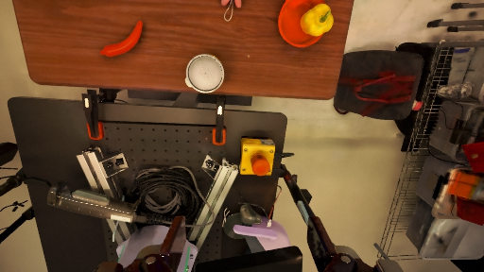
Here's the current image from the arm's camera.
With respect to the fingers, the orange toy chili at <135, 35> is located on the left.
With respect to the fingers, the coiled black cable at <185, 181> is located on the left.
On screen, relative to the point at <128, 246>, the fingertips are higher.
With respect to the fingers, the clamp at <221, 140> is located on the left.
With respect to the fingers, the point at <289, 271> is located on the right.
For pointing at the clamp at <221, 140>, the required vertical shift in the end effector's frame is down.
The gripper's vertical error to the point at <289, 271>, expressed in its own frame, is 8.1 inches down.
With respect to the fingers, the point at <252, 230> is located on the right.
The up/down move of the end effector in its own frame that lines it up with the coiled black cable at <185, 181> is 5.9 inches down.
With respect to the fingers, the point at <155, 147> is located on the left.
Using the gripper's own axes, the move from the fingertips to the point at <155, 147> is 7.9 inches left, 2.5 inches down and 14.2 inches forward.
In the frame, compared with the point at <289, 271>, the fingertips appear higher.
